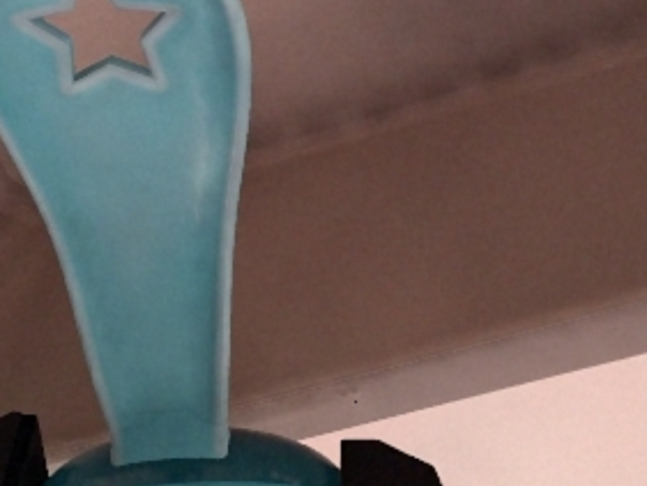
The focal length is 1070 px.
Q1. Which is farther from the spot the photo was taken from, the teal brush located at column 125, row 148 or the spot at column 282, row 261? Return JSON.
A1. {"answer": "spot at column 282, row 261"}

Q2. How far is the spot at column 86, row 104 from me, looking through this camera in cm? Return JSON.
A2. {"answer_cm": 11.1}

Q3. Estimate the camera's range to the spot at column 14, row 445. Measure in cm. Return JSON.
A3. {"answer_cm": 12.9}

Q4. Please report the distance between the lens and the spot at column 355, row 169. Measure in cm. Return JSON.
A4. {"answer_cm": 21.6}

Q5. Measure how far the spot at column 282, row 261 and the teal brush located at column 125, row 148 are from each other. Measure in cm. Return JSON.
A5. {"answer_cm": 8.9}

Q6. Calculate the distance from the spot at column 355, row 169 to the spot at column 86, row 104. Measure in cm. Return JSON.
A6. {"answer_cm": 11.0}

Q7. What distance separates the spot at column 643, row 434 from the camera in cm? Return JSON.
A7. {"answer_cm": 19.1}

